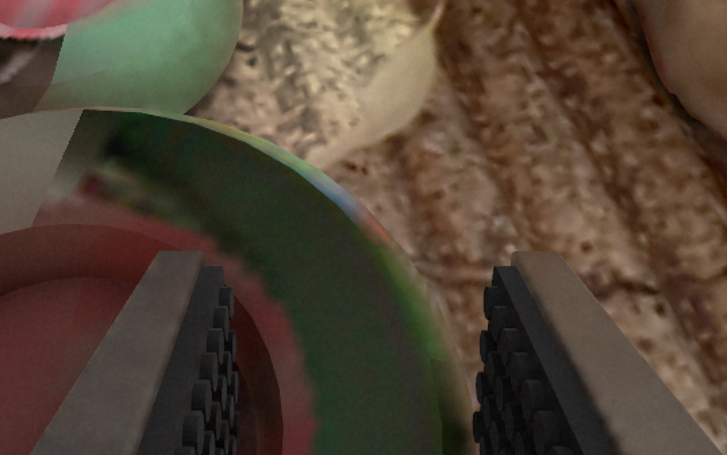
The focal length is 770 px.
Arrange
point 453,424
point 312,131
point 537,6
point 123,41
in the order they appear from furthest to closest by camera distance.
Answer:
point 537,6 → point 312,131 → point 123,41 → point 453,424

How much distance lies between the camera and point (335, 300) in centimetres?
8.4

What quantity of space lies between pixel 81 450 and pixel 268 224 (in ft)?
0.143

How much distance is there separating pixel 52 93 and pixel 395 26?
3.63 inches

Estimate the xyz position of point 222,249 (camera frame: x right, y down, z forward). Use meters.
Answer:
(-0.016, 0.002, 0.085)

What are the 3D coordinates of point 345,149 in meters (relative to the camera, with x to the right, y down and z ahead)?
(-0.005, -0.020, 0.194)

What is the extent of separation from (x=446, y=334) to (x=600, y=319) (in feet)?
0.089

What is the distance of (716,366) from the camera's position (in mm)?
179

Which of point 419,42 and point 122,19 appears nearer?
point 122,19

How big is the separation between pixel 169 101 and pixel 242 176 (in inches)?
4.11

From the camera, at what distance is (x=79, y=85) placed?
0.170 meters

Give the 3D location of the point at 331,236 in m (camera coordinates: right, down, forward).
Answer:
(-0.004, 0.001, 0.087)

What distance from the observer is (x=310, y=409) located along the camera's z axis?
0.078 meters

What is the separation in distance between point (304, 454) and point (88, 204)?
1.48 inches

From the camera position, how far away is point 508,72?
207 millimetres

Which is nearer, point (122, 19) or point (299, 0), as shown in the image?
point (122, 19)

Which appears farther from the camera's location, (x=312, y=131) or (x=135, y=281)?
(x=312, y=131)

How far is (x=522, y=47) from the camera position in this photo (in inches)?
8.30

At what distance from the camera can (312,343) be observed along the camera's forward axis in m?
0.081

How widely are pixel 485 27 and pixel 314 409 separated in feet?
0.519

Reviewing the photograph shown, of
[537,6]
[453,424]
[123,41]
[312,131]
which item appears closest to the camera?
[453,424]

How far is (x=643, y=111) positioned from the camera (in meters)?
0.203

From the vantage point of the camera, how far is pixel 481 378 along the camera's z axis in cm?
7.6
